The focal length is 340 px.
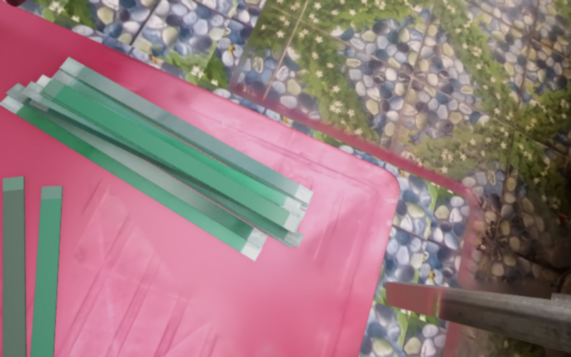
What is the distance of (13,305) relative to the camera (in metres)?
0.311

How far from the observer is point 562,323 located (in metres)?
0.479

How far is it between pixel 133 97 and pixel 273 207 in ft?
0.643

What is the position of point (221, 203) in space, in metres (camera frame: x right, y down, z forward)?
(-0.071, 0.027, 0.375)

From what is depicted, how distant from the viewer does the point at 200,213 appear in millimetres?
369

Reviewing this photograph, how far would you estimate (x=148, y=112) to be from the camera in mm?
376

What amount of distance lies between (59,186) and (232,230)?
7.03 inches

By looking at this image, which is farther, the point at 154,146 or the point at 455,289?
the point at 455,289

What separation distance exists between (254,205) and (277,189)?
3.7 cm

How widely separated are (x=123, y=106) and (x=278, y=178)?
0.188 metres

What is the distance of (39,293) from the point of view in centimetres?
31.8

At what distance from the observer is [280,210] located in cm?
37.8

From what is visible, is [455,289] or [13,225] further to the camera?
[455,289]

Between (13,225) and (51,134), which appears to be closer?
(13,225)

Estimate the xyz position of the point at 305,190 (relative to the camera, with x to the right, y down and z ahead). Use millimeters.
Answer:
(24, 14, 400)

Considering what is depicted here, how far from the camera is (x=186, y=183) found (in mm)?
371

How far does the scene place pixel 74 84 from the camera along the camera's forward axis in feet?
1.194

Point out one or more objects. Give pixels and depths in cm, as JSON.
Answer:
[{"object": "green strip", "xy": [117, 125], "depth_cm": 35.7}, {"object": "grey post", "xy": [490, 314], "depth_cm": 59.8}, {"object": "heaped grey-teal strip", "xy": [75, 68], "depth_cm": 36.8}]
